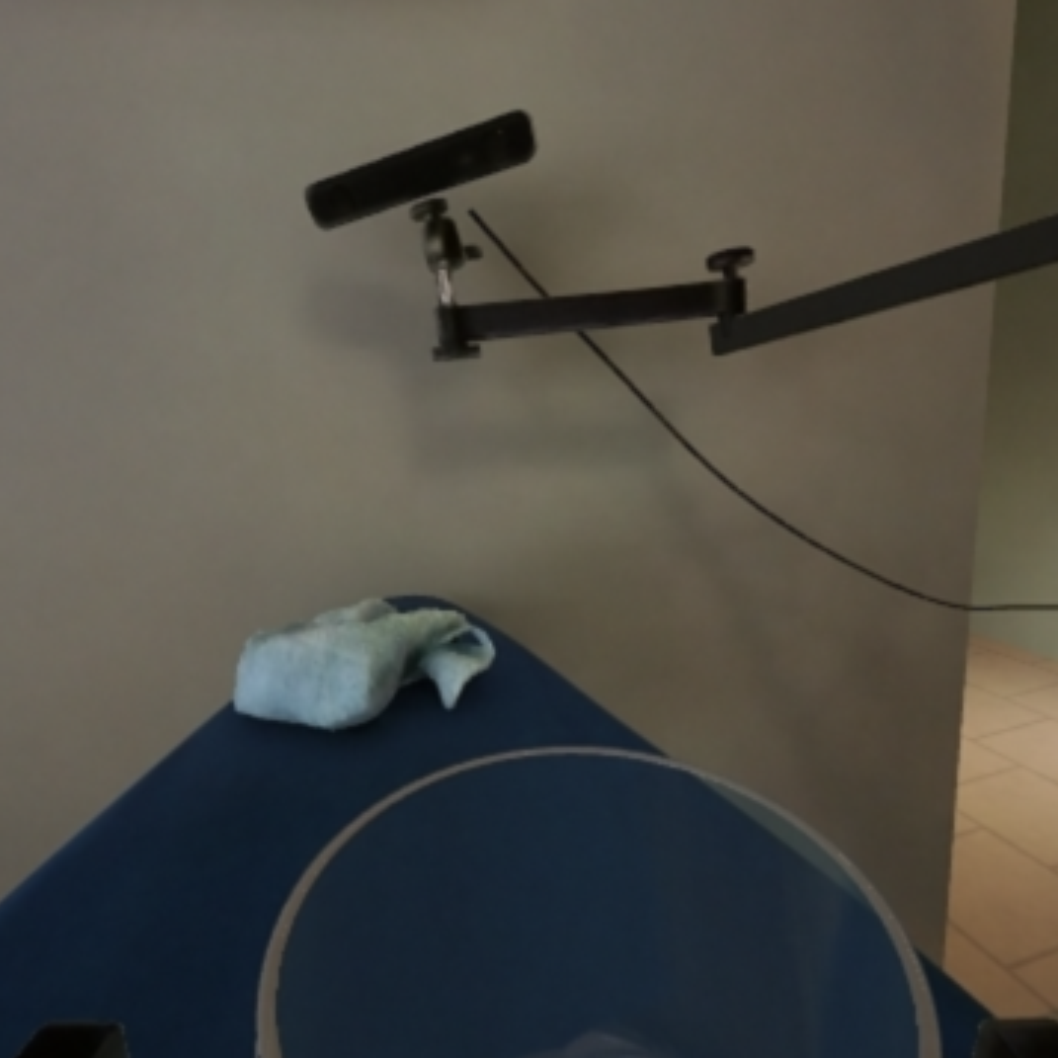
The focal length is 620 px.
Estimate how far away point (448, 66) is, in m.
0.530
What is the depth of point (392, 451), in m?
0.588
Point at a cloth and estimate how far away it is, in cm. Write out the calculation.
Pixel: (354, 647)
Edge pixels: (237, 685), (488, 638)
Apparent size = sqrt((488 - 237)**2 + (685 - 638)**2) = 255 px
True size ~ 14.6 cm
Depth = focal length * true size / apparent size = 620 * 14.6 / 255 = 35.5 cm
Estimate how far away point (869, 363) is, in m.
0.698
